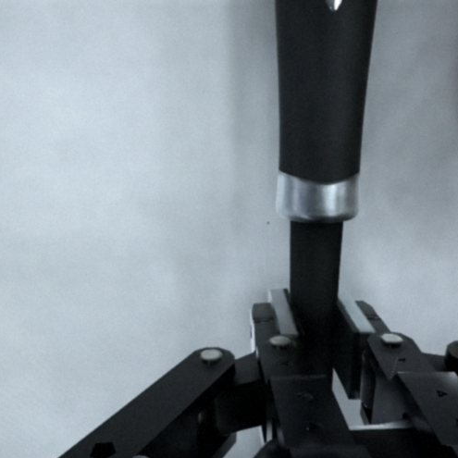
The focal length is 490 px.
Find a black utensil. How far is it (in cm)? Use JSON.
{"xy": [329, 30], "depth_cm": 12.2}
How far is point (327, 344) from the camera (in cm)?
15.2
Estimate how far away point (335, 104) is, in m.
0.13
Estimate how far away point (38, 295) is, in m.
0.20
